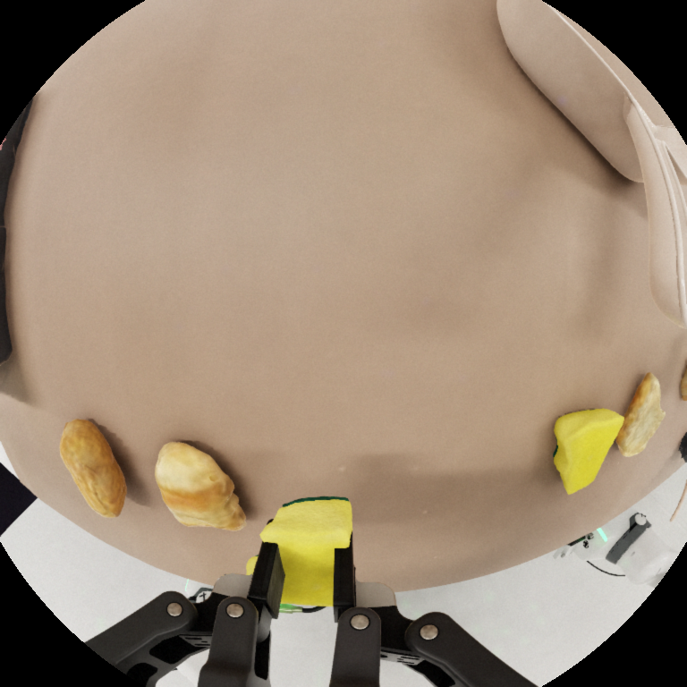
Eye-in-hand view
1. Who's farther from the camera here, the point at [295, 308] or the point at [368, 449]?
The point at [368, 449]
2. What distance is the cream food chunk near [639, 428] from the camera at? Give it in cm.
14 cm
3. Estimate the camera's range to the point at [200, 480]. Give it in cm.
13 cm
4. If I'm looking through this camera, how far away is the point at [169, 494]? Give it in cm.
13 cm
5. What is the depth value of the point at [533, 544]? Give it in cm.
20 cm
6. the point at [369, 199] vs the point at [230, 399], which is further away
The point at [230, 399]
